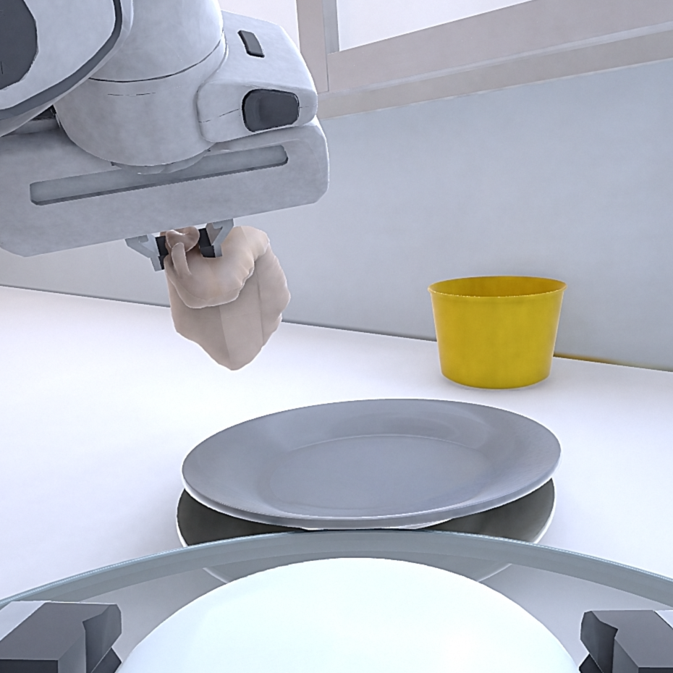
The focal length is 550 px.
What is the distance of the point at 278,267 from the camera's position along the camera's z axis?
1.473 ft

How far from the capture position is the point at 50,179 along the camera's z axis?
308mm

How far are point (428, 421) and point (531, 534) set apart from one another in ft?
0.501

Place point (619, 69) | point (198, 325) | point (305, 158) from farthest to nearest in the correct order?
1. point (619, 69)
2. point (198, 325)
3. point (305, 158)

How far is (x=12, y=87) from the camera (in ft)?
0.619

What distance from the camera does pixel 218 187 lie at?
347 mm

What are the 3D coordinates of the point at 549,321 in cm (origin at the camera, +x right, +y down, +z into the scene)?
(20.8, -1.4, 52.2)

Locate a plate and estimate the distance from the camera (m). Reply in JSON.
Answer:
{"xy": [417, 479], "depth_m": 0.317}

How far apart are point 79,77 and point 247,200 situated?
0.534 ft

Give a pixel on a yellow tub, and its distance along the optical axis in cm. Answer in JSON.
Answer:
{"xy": [477, 352], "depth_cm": 52.8}

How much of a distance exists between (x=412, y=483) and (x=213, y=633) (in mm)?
243

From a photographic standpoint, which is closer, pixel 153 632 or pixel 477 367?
pixel 153 632

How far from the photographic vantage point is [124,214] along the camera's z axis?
0.341m

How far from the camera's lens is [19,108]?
193 millimetres

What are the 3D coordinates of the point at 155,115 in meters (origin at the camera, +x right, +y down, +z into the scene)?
(-0.083, -0.102, 0.267)

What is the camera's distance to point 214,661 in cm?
7.3

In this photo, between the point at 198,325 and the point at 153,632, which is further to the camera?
the point at 198,325

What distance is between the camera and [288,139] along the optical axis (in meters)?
0.324

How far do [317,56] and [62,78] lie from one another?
0.580m
